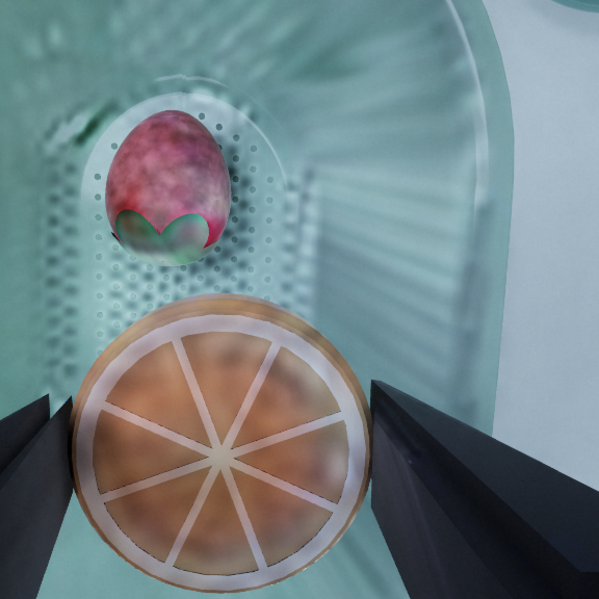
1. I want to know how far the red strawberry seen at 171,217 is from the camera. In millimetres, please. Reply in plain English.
The camera sees the red strawberry seen at 171,217 at a depth of 172 millimetres.
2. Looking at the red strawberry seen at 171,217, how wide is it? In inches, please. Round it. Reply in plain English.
The estimated width of the red strawberry seen at 171,217 is 2 inches.
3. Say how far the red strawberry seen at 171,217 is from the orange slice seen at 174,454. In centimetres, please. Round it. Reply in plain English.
Taking depth into account, the red strawberry seen at 171,217 and the orange slice seen at 174,454 are 10 centimetres apart.
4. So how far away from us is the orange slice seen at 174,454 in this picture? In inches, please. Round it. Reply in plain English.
The orange slice seen at 174,454 is at a depth of 3 inches.
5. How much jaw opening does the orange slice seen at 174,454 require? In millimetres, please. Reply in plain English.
The physical width of the orange slice seen at 174,454 comes out to 54 millimetres.
